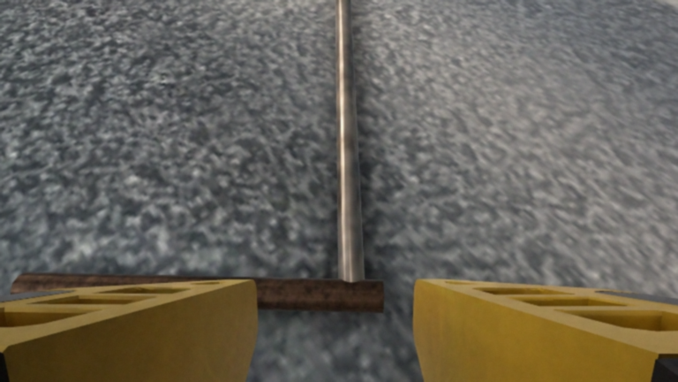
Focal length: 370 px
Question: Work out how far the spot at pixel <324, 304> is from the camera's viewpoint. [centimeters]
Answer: I'd estimate 11.7 centimeters.

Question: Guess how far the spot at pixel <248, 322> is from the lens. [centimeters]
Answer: It's 7.9 centimeters away.

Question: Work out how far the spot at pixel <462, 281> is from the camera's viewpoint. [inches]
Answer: 2.9 inches from the camera.

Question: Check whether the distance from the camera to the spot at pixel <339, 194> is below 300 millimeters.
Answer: yes

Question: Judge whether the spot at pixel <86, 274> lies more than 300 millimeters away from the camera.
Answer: no

